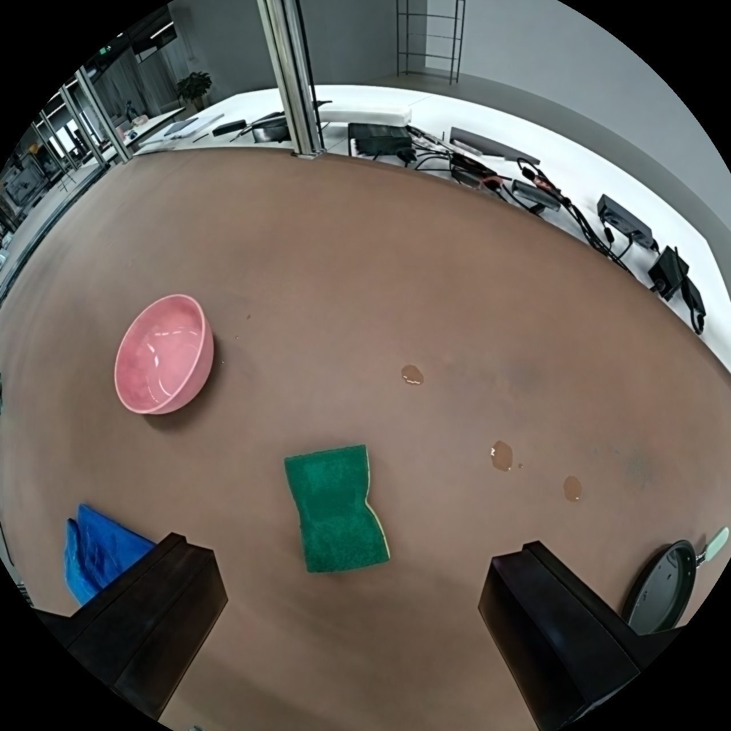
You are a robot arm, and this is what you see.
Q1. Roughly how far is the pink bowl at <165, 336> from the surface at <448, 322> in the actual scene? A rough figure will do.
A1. ~0.34 metres

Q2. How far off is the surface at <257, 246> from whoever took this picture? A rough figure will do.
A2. ~0.36 metres

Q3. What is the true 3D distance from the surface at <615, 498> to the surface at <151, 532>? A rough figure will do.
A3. ~0.52 metres

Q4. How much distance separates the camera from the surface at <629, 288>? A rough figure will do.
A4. ~0.31 metres

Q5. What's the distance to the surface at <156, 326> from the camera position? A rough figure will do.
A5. ~0.28 metres

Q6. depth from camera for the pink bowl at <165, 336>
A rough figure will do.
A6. ~0.29 metres

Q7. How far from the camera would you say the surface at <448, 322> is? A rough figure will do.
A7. ~0.29 metres

